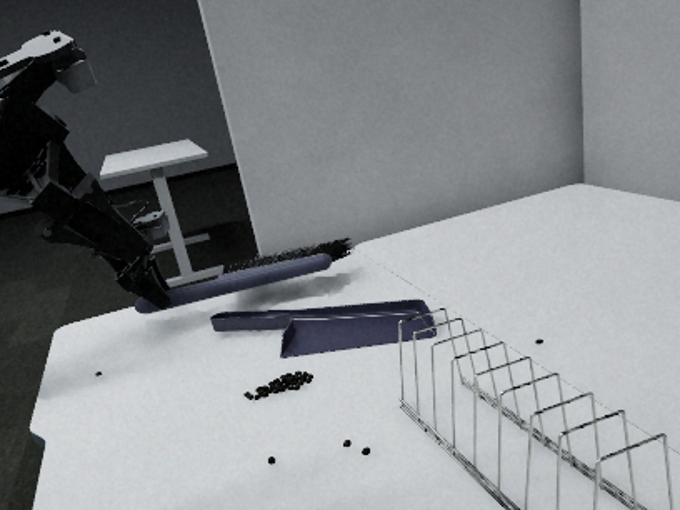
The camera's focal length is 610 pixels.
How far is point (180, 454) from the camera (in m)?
0.68
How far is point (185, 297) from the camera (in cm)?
102.3
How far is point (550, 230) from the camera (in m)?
1.18
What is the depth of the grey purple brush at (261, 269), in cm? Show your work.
True size ≈ 33.0 cm
Opposite edges: (167, 293), (349, 247)
Size in pixels = √((349 − 167)² + (293 − 247)²) = 188 px
Depth = focal length × true size / size in pixels = 610 × 33.0 / 188 = 107.1 cm
